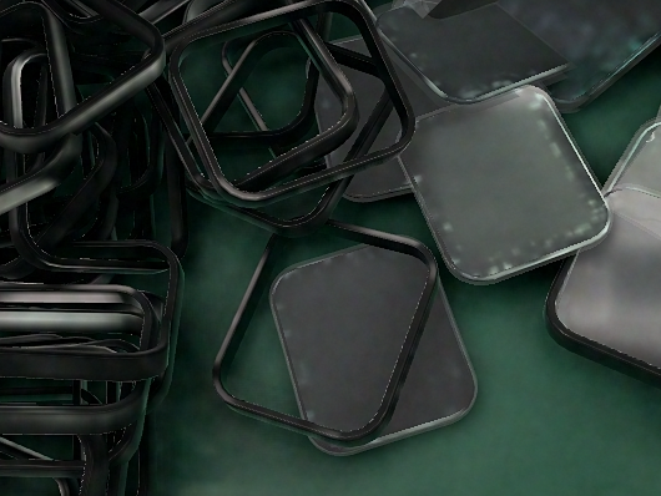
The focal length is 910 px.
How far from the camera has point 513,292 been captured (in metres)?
0.18

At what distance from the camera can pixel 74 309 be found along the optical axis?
182 millimetres

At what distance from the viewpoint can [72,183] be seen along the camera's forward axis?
0.679 feet

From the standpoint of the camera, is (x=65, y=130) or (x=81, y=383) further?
(x=81, y=383)

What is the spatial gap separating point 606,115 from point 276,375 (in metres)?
0.09

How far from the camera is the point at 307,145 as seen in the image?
7.05 inches

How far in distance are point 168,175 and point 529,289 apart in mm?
79

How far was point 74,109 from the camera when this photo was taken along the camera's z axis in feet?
0.51

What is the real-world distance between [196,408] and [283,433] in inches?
0.73

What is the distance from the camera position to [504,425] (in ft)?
0.56

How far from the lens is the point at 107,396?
0.582 ft

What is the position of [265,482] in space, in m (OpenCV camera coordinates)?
(-0.012, 0.045, 0.172)

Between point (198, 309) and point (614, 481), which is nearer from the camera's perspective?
point (614, 481)

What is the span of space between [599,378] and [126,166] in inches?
4.41

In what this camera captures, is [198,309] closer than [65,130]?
No

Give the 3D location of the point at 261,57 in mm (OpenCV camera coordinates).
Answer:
(-16, -43, 209)

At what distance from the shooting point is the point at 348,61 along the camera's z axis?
7.88 inches
